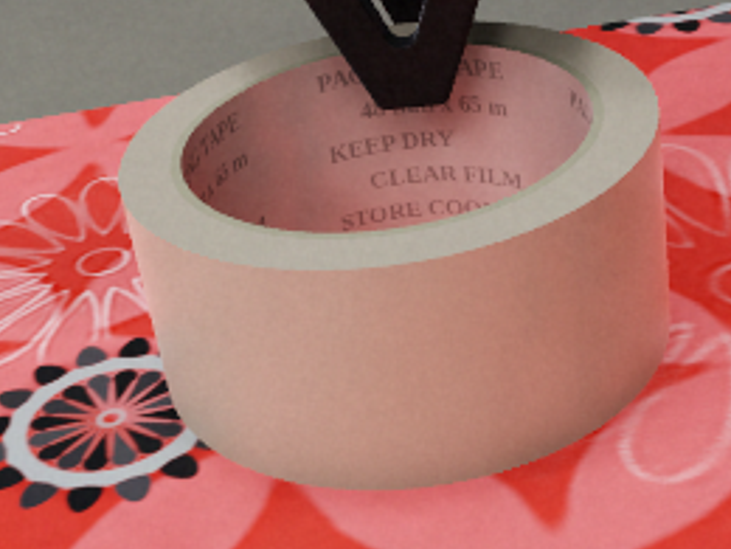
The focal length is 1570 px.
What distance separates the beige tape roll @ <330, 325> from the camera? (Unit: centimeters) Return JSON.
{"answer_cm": 25.7}
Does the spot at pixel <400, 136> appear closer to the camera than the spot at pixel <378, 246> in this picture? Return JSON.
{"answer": false}
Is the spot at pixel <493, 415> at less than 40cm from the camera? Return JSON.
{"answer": true}
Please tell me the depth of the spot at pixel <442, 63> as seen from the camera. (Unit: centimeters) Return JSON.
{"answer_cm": 30.8}
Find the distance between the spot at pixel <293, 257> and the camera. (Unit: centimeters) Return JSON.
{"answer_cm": 25.6}
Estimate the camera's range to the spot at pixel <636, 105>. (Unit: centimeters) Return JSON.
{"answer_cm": 28.6}
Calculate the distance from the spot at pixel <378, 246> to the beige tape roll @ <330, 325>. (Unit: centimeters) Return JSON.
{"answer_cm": 1.5}
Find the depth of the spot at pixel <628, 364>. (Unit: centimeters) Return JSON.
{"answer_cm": 28.1}
